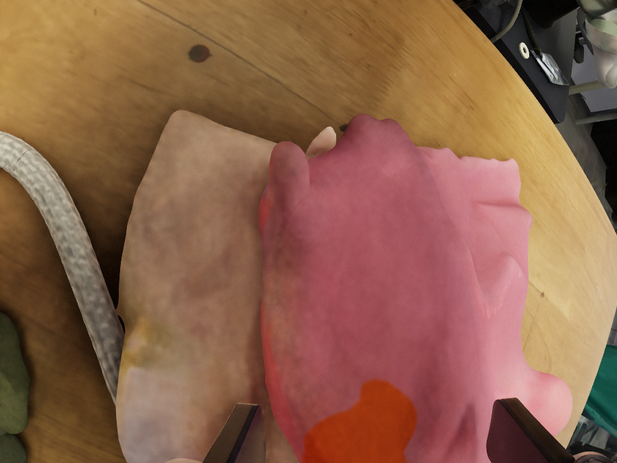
sideways + vertical offset from gripper axis to the controller -> 28.5 cm to the right and 26.6 cm up, then it's aligned.
What translation, sideways and vertical only, points the jaws at point (281, 56)? -> 4.0 cm to the left and 14.0 cm up.
I need the offset from my fingertips to point (399, 5) along my own left/right, up/down and forward/back axes. -> 2.2 cm to the right, 19.4 cm up and 9.2 cm forward in the gripper frame.
